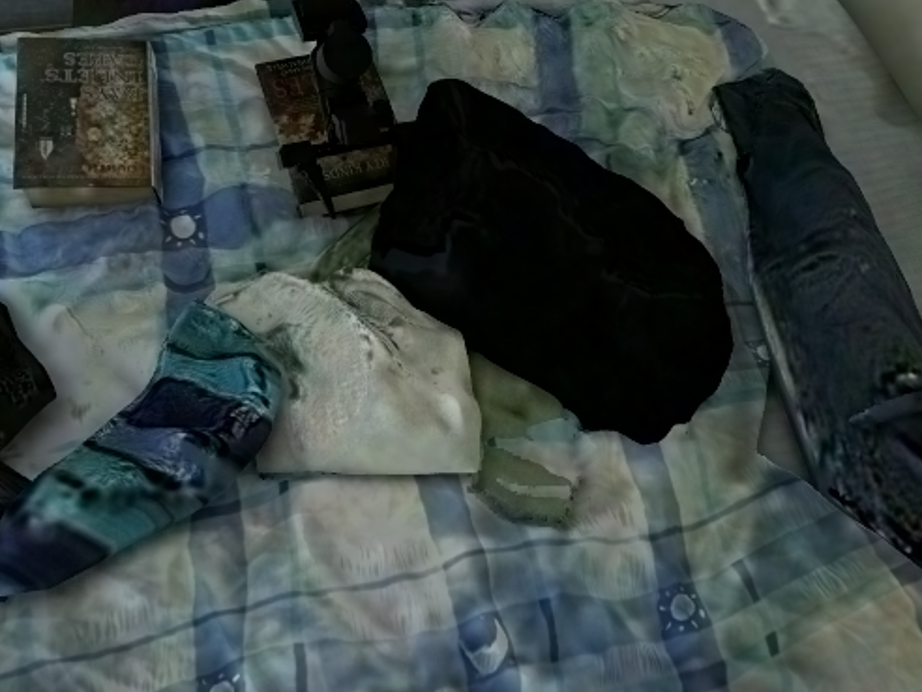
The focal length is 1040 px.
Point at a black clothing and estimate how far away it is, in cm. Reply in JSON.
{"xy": [593, 280], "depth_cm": 126.6}
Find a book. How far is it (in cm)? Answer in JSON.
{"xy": [74, 154], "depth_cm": 127.1}
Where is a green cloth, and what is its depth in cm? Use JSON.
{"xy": [525, 400], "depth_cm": 123.6}
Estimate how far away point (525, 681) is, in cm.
100.7
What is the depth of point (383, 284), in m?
1.229
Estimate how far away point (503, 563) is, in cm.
109.1
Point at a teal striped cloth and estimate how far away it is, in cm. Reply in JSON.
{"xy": [68, 507], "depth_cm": 99.7}
